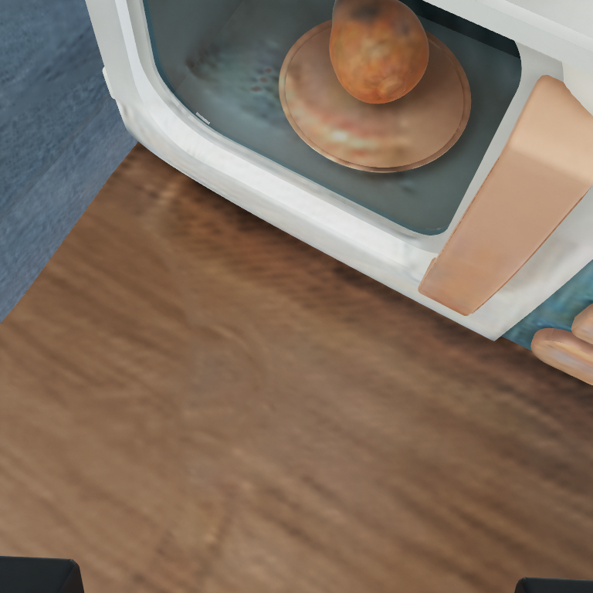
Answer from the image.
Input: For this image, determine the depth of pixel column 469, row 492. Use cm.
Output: 24.0 centimetres
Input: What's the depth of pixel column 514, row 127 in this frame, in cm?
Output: 14.5 centimetres
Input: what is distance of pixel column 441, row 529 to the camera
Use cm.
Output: 23.5 centimetres
